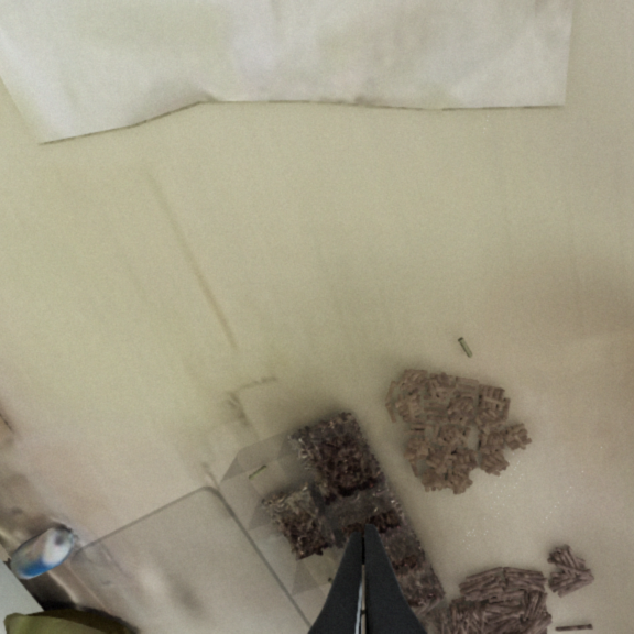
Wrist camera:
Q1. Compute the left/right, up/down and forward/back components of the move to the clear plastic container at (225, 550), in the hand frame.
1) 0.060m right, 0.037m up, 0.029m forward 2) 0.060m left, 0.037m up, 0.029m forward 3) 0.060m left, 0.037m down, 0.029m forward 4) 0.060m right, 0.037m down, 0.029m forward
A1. 3

